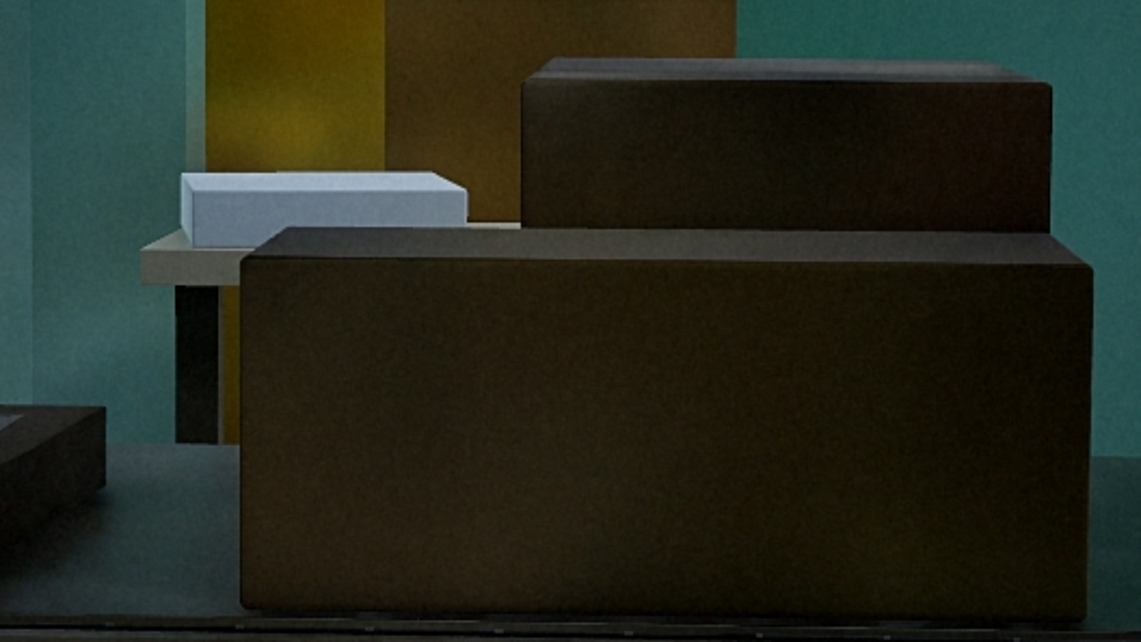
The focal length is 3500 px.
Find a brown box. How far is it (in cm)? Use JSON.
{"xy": [357, 489], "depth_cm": 107.4}
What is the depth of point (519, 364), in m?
1.07
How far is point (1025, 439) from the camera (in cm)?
106.0
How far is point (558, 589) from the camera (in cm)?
107.3
